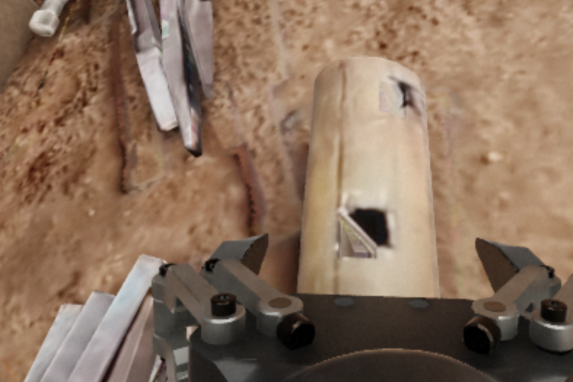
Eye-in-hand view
My camera shows the spot at column 169, row 168; should I move up or down in this frame to point straight at it? Reply in plain English. For the fingers to point right at the spot at column 169, row 168, the wrist-cam view says move up.
does the tool need to go right to center on the spot at column 169, row 168
Reply YES or NO. NO.
Could you work out the full three-part move from my fingertips to the spot at column 80, row 277? Reply in plain English. The arm brings its fingertips to the spot at column 80, row 277 by translating the gripper 6.9 inches left, 1.9 inches down and 2.7 inches forward.
How much approach distance remains between the fingertips and the spot at column 169, row 168? Reply in plain English. For the fingertips to be even with the spot at column 169, row 168, the arm must advance 4.0 inches.
